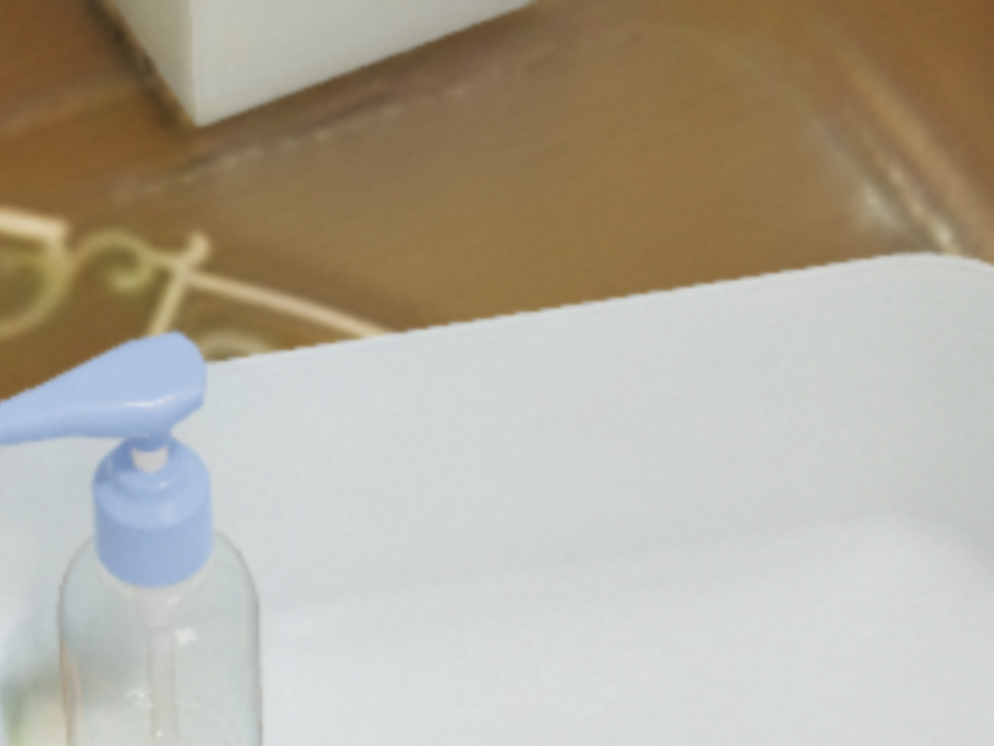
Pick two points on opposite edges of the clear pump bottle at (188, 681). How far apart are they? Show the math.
Actual span ~ 3.5 cm
Opposite edges: (63, 688), (262, 677)
Apparent span = sqrt((262 - 63)**2 + (688 - 677)**2) = 199 px
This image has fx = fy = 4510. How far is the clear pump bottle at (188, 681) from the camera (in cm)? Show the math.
Depth = focal length * actual span / apparent span = 4510 * 3.5 / 199 = 79.3 cm
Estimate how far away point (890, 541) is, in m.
0.84
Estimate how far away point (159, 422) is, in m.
0.73
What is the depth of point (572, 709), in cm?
81.8
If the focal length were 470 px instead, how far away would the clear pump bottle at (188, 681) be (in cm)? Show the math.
Depth = focal length * actual span / apparent span = 470 * 3.5 / 199 = 8.3 cm
